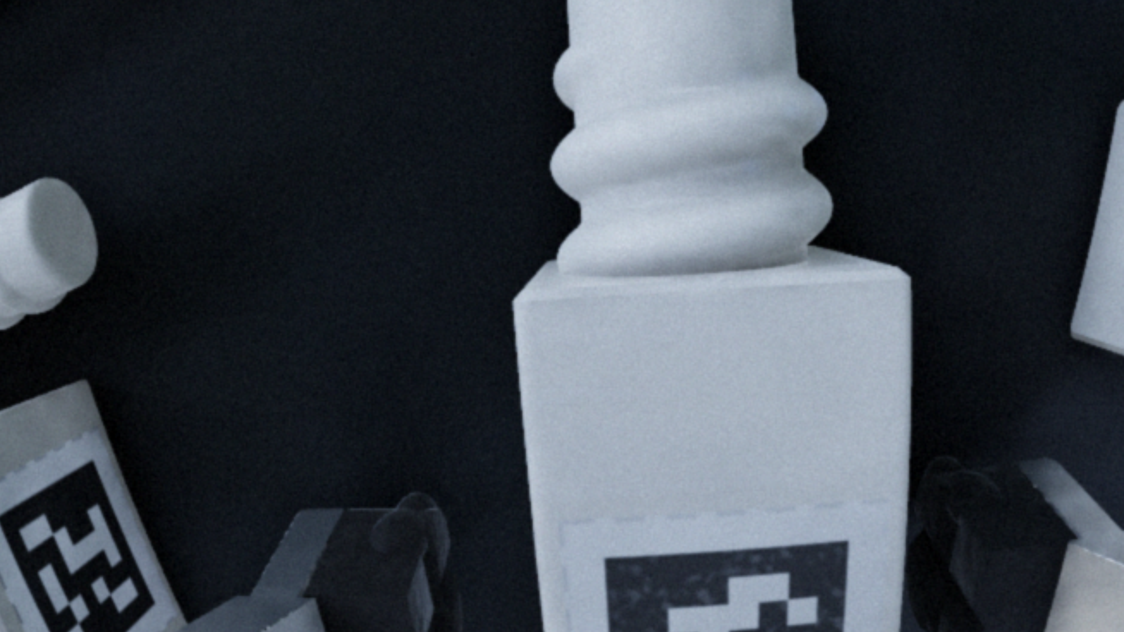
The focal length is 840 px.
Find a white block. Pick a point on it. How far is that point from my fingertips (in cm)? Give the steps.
Where the fingertips would meet: pixel (686, 548), depth ≈ 8.5 cm
White block: pixel (679, 435), depth ≈ 6.2 cm
Ahead = object depth - fingertip depth = 6.2 - 8.5 = -2.3 cm
Right of the fingertips ≈ -0.3 cm
Down from the fingertips ≈ -1.5 cm
Distance = √(ahead² + right² + down²) = √((-2.3)² + (-0.3)² + (-1.5)²) = 2.8 cm
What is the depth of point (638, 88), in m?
0.063
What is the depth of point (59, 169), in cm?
8.8
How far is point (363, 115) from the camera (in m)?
0.087
